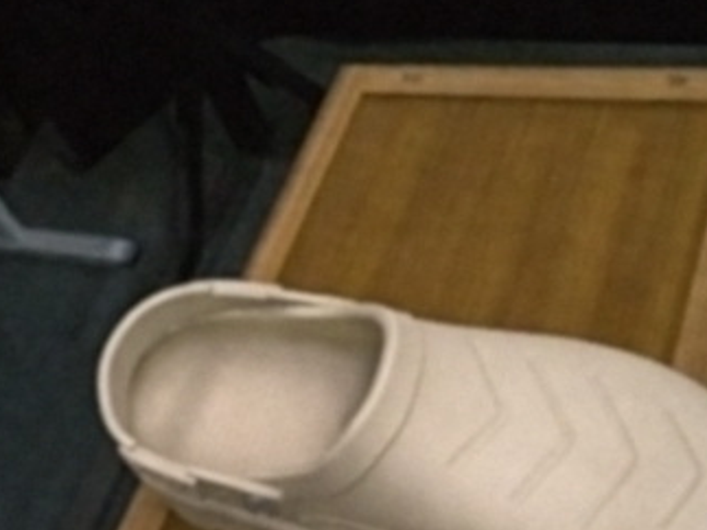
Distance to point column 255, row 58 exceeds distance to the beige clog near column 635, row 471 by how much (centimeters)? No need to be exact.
Approx. 154 centimeters.

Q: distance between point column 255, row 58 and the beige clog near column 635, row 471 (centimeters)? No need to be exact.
Approx. 162 centimeters.

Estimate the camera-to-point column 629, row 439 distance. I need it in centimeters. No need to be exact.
Approx. 30 centimeters.

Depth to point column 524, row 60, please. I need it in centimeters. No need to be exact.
Approx. 202 centimeters.

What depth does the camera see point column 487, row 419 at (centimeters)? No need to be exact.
Approx. 30 centimeters.

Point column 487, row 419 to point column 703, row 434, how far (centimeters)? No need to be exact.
Approx. 7 centimeters.

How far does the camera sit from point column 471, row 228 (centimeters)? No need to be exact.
Approx. 45 centimeters.

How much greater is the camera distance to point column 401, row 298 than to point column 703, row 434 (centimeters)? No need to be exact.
Approx. 15 centimeters.

